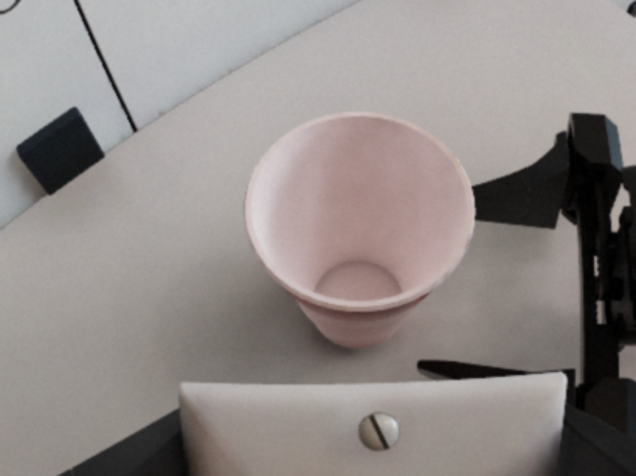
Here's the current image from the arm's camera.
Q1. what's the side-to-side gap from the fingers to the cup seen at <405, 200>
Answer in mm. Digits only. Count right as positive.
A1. 22

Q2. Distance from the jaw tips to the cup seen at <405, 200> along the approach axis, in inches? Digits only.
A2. 7.0

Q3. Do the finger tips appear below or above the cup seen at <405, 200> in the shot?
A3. below

